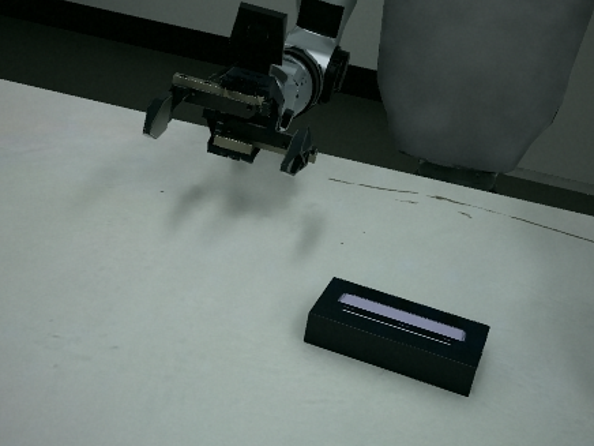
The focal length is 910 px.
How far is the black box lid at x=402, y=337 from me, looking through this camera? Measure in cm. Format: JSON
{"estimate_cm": 57.2}
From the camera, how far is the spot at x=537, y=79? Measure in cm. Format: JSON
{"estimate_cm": 86.6}
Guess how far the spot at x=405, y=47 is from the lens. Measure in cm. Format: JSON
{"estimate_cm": 88.3}
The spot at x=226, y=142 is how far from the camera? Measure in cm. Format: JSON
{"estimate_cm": 67.9}
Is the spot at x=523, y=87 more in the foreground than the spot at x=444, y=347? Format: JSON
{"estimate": false}
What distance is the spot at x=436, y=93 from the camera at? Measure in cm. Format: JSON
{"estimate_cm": 89.3}
